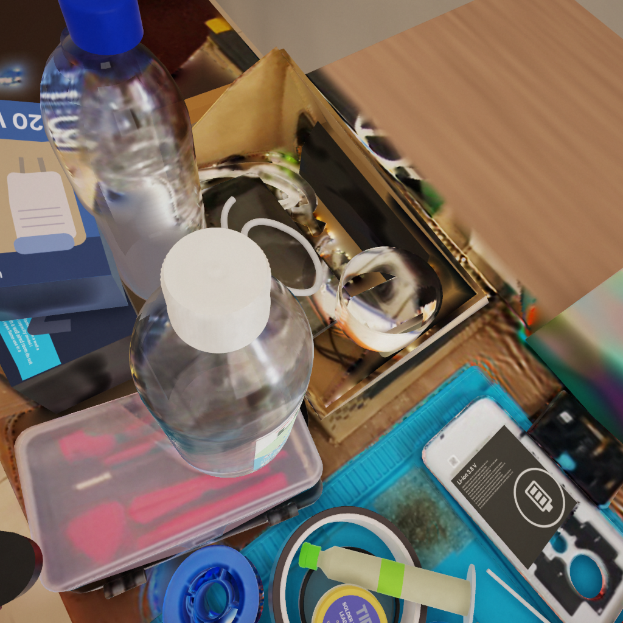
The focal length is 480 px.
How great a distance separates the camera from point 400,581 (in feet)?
0.894

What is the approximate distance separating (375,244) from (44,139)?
238 millimetres

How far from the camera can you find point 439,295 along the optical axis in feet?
0.973

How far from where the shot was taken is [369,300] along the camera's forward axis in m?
0.323

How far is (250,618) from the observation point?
10.38 inches

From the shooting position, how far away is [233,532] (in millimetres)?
287

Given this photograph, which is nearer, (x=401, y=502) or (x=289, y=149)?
(x=401, y=502)

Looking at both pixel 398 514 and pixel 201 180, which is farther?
pixel 201 180

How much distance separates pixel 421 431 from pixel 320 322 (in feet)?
0.360

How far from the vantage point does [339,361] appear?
1.192 ft

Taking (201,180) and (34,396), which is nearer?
(34,396)

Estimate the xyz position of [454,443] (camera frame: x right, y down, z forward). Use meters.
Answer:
(0.101, 0.093, 0.338)

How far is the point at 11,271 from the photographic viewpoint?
0.253 m

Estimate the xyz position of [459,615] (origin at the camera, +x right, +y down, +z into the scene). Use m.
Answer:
(0.093, 0.192, 0.302)

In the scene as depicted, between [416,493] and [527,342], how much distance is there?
0.513ft

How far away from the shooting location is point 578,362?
0.355 m

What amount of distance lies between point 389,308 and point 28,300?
0.216 meters
